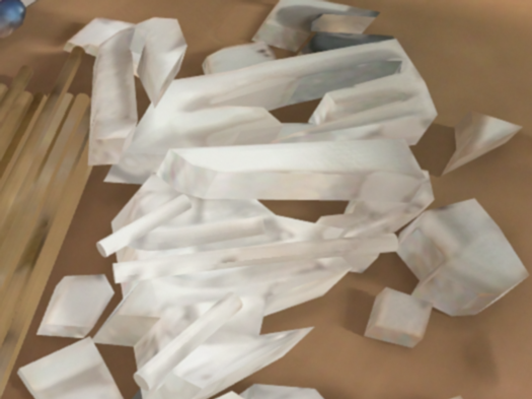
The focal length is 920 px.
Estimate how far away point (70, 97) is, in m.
0.29
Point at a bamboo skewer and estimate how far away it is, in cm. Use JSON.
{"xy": [34, 294], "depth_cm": 22.5}
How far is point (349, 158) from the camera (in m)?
0.23
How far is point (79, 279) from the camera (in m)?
0.23
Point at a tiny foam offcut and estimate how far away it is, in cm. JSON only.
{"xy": [392, 313], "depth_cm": 21.6}
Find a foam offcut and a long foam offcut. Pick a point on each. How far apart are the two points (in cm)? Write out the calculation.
Foam offcut: pixel (460, 270), depth ≈ 21.7 cm
Long foam offcut: pixel (329, 180), depth ≈ 22.6 cm
Offset across the image ≈ 3.8 cm
Depth offset = 22.6 - 21.7 = 0.9 cm
Total distance = √(offset across the image² + depth offset²) = √(3.8² + 0.9²) = 3.9 cm
